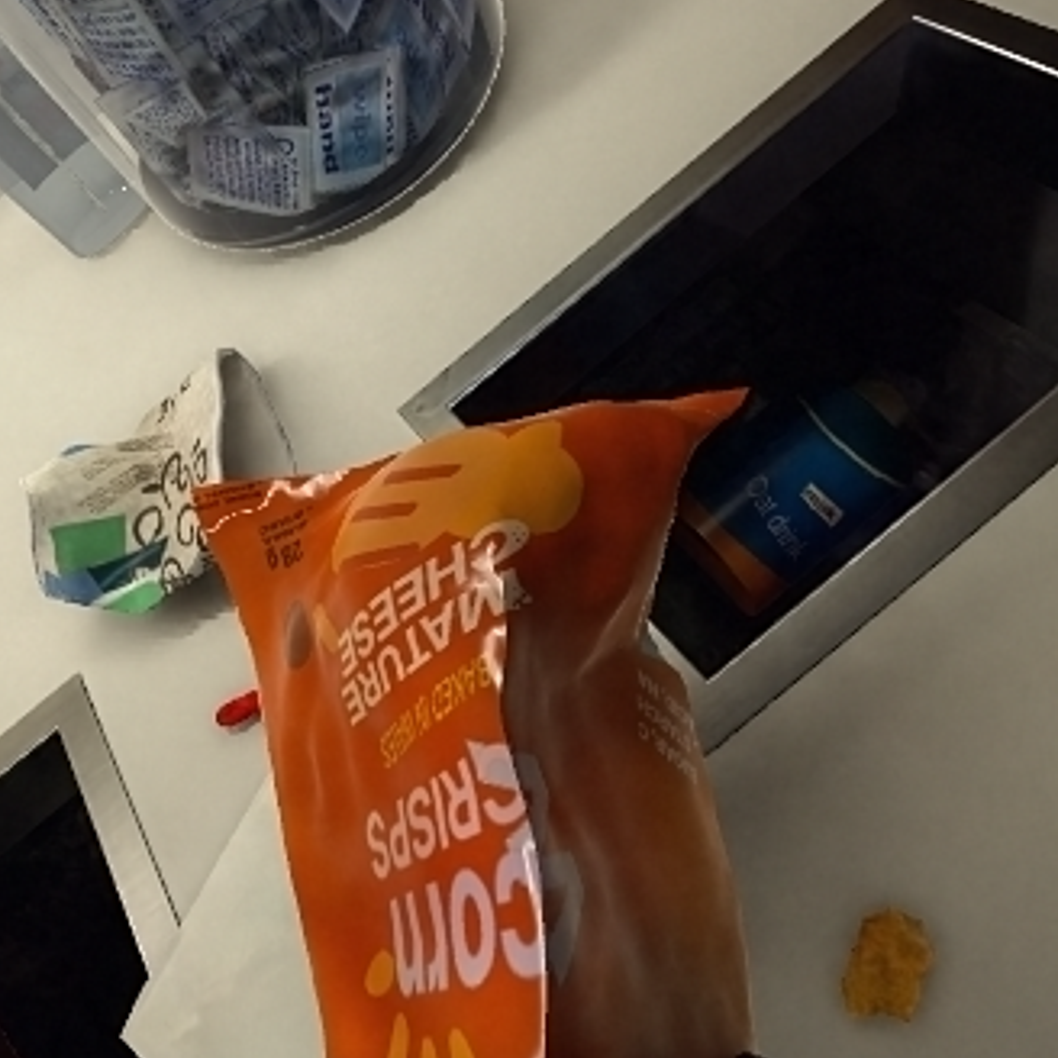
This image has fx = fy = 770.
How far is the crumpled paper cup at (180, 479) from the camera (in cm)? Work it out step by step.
Physical span ≈ 12.0 cm
Edges: (36, 576), (277, 415)
Span in the image = √((277 - 36)² + (576 - 415)²) = 290 px
Depth = focal length · physical span / span in the image = 770 · 12.0 / 290 = 31.9 cm
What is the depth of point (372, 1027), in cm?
12.6
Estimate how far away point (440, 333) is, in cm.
34.4
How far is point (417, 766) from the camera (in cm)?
12.4
